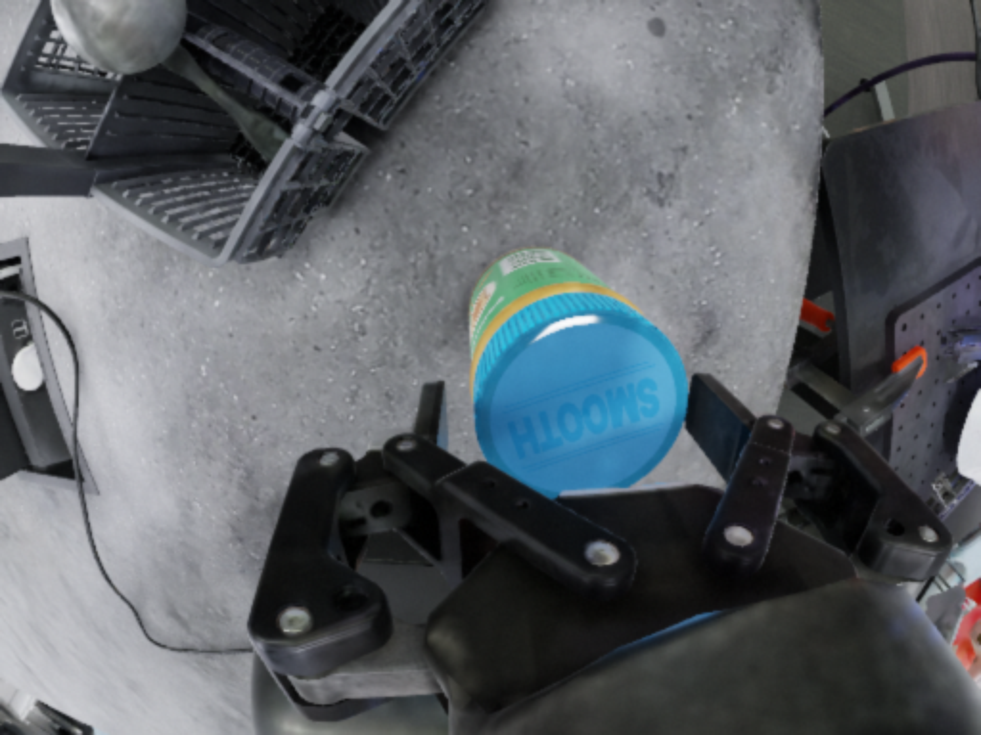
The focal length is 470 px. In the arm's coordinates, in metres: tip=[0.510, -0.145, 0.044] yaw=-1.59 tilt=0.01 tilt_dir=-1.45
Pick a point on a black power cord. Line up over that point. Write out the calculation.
Black power cord: pixel (8, 284)
Spot straight below the gripper: (530, 309)
Error right in the image ≈ -0.418 m
Error up in the image ≈ 0.052 m
Image right, in the arm's axes = (cos(yaw), sin(yaw)) = (cos(-1.59), sin(-1.59)) = (-0.019, -1.000)
Image up, in the arm's axes = (-sin(yaw), cos(yaw)) = (1.000, -0.019)
Move = error right × image right + error up × image up = -0.418 × (-0.019, -1.000) + 0.052 × (1.000, -0.019) = (0.060, 0.417) m
New position = tip + move = (0.510, -0.145) + (0.060, 0.417) = (0.570, 0.272) m
Length of the move = √(0.060² + 0.417²) = 0.421 m
Lined up already (within 0.02 m)? 0.421 ≥ 0.02, so no
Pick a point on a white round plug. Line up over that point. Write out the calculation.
White round plug: pixel (27, 356)
Spot straight below the gripper: (530, 309)
Error right in the image ≈ -0.415 m
Error up in the image ≈ -0.013 m
Image right, in the arm's axes = (cos(yaw), sin(yaw)) = (cos(-1.59), sin(-1.59)) = (-0.019, -1.000)
Image up, in the arm's axes = (-sin(yaw), cos(yaw)) = (1.000, -0.019)
Move = error right × image right + error up × image up = -0.415 × (-0.019, -1.000) + (-0.013) × (1.000, -0.019) = (-0.005, 0.415) m
New position = tip + move = (0.510, -0.145) + (-0.005, 0.415) = (0.505, 0.270) m
Length of the move = √((-0.005)² + 0.415²) = 0.415 m
Lined up already (within 0.02 m)? 0.415 ≥ 0.02, so no
